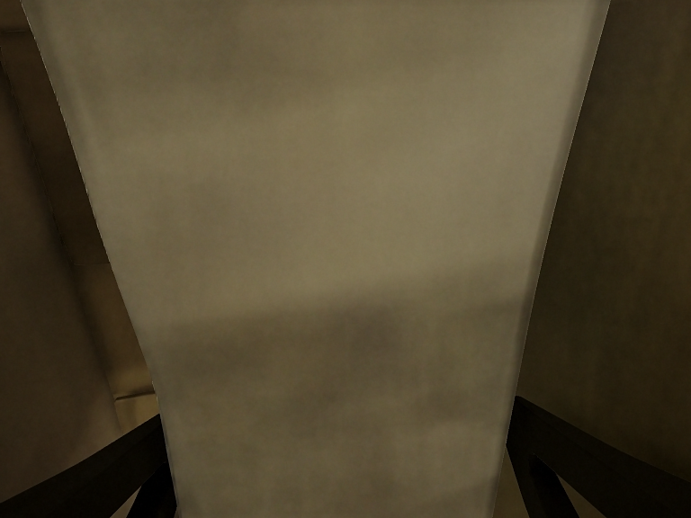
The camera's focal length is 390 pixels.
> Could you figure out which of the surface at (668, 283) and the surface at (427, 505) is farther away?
the surface at (427, 505)
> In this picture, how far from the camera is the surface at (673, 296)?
3 inches
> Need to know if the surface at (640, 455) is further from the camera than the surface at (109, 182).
yes
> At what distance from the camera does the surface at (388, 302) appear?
3 inches
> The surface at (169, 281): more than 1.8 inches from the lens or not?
yes
